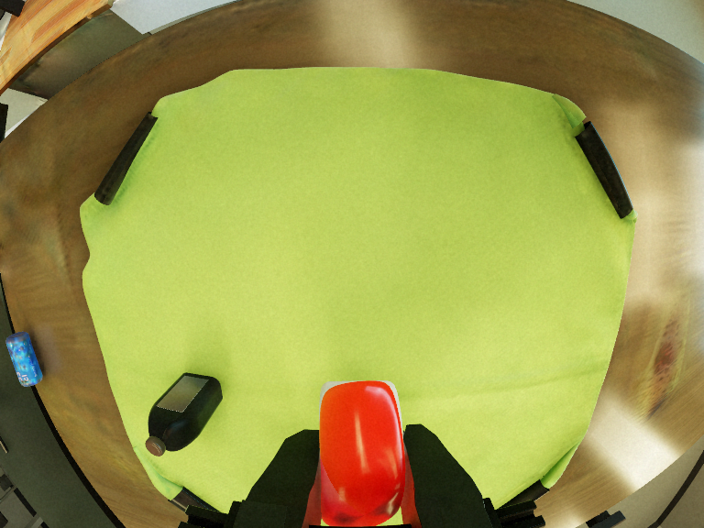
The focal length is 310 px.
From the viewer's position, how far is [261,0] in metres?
0.10

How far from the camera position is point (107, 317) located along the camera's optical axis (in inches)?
4.84

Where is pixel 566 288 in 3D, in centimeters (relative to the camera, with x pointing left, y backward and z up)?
(-10.2, -12.1, -1.2)

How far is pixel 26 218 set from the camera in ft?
0.38

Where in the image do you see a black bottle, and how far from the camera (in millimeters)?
[197,401], 107 millimeters

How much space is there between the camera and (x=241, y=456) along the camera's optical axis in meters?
0.14

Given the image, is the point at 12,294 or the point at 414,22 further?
the point at 12,294

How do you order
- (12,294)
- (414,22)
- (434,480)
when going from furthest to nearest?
(12,294) > (414,22) > (434,480)

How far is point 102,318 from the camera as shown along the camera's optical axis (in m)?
0.12

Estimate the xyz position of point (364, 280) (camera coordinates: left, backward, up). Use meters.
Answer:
(-0.005, -0.120, -0.006)

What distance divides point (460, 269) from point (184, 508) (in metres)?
0.22

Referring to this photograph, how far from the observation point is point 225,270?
0.391 feet

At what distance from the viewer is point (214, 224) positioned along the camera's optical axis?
11.6cm

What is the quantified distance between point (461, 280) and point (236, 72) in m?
0.13

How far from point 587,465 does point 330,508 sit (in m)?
0.21

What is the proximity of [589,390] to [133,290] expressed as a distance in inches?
9.94

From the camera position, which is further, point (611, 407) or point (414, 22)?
point (611, 407)

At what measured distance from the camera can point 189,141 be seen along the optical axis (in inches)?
4.31

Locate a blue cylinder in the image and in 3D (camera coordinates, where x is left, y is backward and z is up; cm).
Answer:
(21, 346), at (22.7, -11.5, -5.6)
